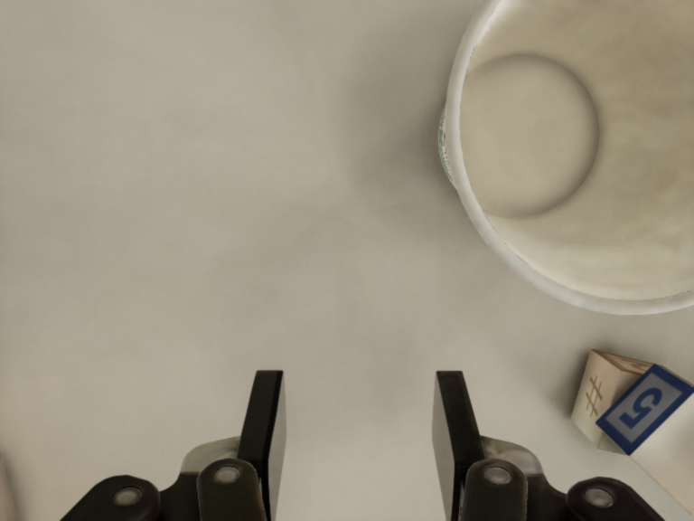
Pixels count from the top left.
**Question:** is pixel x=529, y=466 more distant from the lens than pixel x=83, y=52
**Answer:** No.

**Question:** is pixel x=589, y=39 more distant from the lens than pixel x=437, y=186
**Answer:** No.

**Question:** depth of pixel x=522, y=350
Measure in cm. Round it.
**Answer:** 29

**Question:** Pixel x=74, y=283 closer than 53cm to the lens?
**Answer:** Yes.

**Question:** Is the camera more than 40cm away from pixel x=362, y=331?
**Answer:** No.

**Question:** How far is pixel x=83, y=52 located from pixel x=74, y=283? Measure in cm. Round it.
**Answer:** 9

